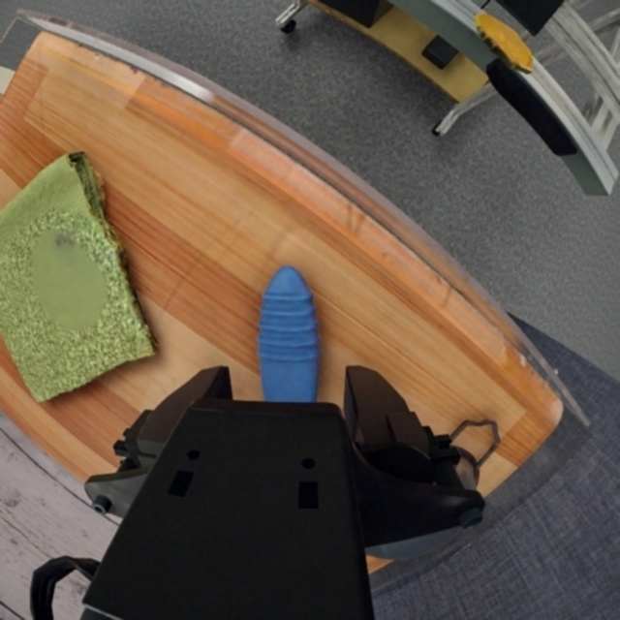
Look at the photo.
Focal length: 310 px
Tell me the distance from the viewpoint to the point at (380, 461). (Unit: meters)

Around 0.062 m

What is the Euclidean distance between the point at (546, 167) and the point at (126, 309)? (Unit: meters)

Around 0.986 m

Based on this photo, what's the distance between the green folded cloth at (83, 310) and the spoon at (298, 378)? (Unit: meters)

Around 0.100 m

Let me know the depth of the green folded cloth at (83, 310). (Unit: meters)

Around 0.113 m

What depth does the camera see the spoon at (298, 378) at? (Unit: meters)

Around 0.113 m

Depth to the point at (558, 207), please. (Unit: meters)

Around 0.660 m

